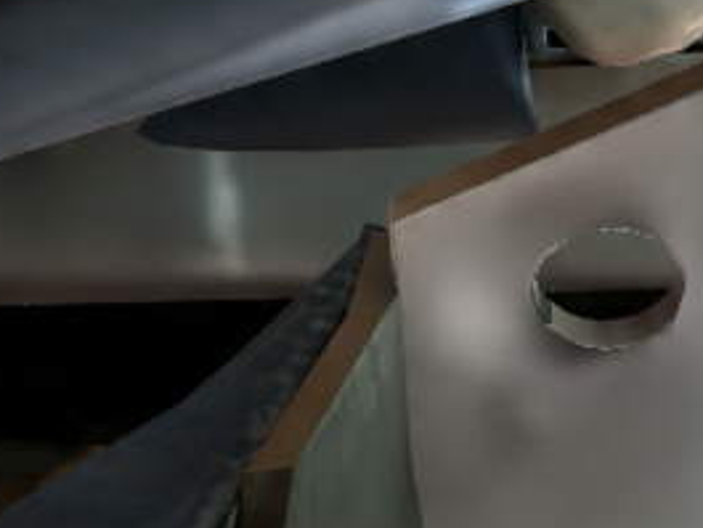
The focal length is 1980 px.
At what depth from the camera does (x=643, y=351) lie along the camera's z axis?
0.130 m

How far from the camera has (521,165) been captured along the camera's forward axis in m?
0.122

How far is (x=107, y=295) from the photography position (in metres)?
0.223

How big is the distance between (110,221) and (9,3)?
3.2 centimetres

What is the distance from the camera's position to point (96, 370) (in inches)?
13.93

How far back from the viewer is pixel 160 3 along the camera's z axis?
0.195 metres

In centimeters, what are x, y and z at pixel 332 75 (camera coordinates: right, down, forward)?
(-0.2, -2.0, 21.1)

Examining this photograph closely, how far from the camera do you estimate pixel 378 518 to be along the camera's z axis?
12.2 cm

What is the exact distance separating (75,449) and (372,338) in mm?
235

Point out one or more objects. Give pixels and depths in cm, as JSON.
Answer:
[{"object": "grey slab", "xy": [584, 516], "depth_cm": 14.0}]

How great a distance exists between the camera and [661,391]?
13.2cm

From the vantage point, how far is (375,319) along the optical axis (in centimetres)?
12.0

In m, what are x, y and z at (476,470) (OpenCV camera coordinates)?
(0.009, 0.014, 0.138)
